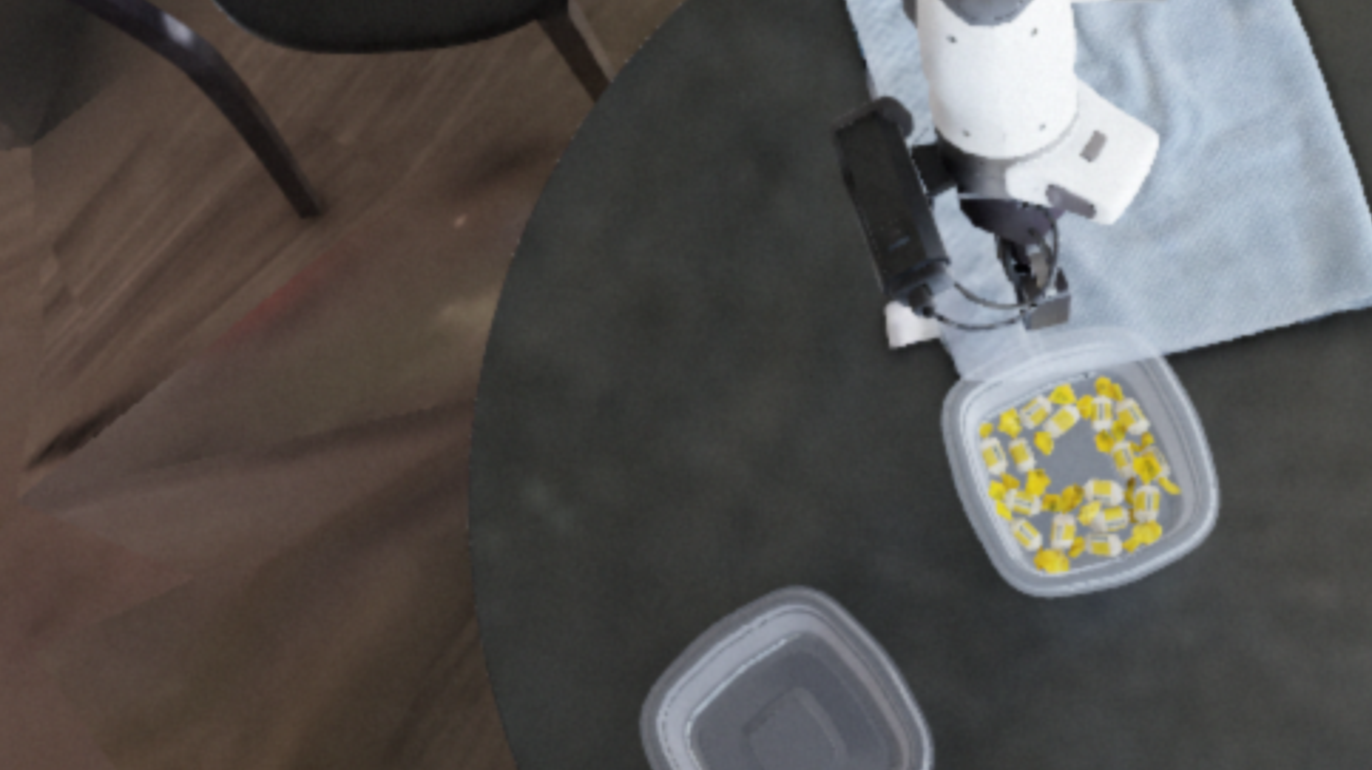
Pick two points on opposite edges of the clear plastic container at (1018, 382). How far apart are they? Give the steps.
Physical size ≈ 18.2 cm
Opposite edges: (1022, 344), (1139, 579)
Apparent size = √((1139 - 1022)² + (579 - 344)²) = 263 px
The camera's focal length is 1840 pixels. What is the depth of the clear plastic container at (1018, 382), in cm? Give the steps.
Depth = focal length × physical size / apparent size = 1840 × 18.2 / 263 = 127.3 cm
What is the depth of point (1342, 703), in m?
1.259
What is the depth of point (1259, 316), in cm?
136.2
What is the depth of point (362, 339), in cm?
229.0
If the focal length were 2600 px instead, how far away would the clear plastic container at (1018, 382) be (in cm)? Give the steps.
Depth = focal length × physical size / apparent size = 2600 × 18.2 / 263 = 179.9 cm
